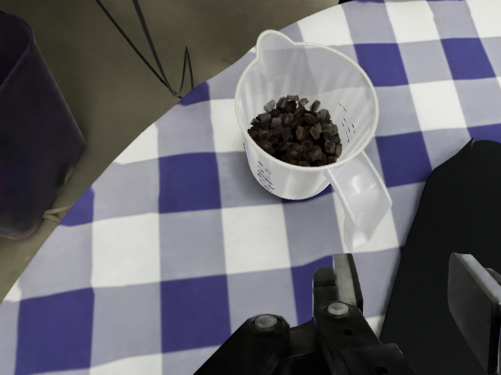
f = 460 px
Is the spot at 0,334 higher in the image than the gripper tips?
no
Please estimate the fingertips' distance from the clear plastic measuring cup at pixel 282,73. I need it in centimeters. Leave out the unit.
17.2
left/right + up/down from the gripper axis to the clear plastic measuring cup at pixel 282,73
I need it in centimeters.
4.9 to the left; 7.0 up
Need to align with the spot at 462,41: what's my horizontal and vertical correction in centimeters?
10.6 to the right; 9.8 up
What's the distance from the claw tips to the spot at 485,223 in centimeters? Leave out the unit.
18.9
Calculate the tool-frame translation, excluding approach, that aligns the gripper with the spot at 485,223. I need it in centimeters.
9.4 to the right; 3.6 down
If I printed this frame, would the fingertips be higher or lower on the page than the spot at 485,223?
lower
